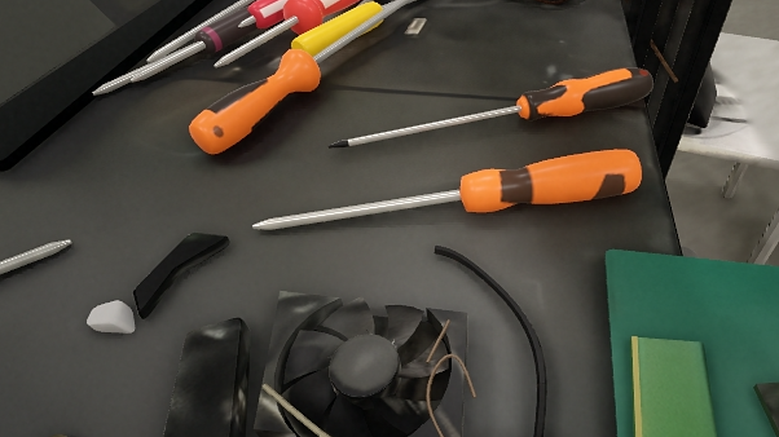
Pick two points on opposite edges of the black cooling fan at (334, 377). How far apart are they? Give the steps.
Actual span: about 9.8 cm
Edges: (265, 366), (464, 399)
Span in the image = sqrt((464 - 265)^2 + (399 - 366)^2) = 202 px
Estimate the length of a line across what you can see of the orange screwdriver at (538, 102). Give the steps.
Actual span: about 25.5 cm
Edges: (328, 145), (653, 80)
Span in the image = sqrt((653 - 328)^2 + (145 - 80)^2) = 331 px
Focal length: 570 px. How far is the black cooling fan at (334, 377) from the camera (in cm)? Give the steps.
Depth = focal length * actual span / span in the image = 570 * 9.8 / 202 = 27.7 cm
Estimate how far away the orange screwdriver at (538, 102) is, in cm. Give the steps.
Depth = focal length * actual span / span in the image = 570 * 25.5 / 331 = 43.9 cm
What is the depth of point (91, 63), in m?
0.465
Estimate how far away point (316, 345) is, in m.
0.287
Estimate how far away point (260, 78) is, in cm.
47.6
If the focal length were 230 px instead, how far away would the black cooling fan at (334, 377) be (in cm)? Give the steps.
Depth = focal length * actual span / span in the image = 230 * 9.8 / 202 = 11.2 cm
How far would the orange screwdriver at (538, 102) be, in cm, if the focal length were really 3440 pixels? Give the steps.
Depth = focal length * actual span / span in the image = 3440 * 25.5 / 331 = 265.0 cm
